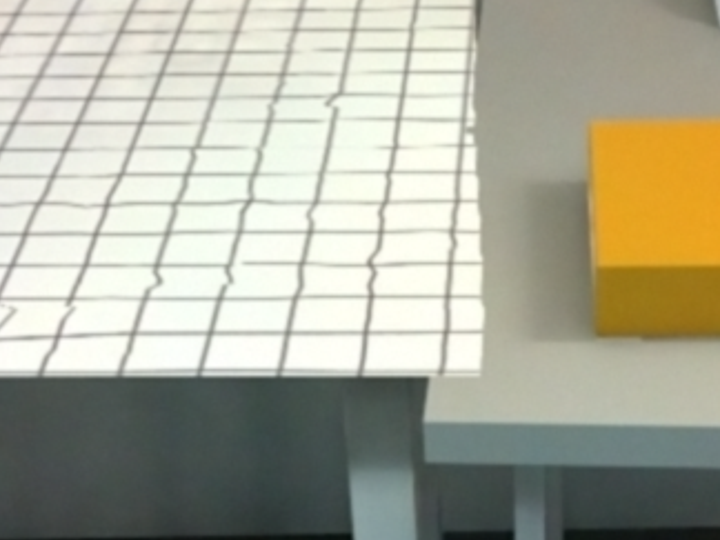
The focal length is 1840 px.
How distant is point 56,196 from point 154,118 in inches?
4.86

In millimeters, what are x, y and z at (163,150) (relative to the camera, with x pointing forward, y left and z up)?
(1327, 141, 86)

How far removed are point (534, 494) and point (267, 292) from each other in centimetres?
26.1

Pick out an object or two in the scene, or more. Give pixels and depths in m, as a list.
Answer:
- orange box (698, 270): 1.060 m

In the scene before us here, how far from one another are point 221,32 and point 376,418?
16.80 inches

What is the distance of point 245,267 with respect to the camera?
118.5cm

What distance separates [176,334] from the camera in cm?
112.5

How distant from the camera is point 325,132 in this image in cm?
133.6

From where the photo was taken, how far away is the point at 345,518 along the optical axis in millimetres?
1975

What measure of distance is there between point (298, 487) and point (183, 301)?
828 millimetres

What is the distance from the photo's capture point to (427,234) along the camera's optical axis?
1.21 meters

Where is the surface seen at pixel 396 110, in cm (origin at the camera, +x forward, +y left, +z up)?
(135.9, -2.7, 11.8)

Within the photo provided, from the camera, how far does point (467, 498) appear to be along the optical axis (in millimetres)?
1951

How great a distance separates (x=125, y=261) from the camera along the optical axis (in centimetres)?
120.1

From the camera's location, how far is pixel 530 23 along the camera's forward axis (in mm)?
1473
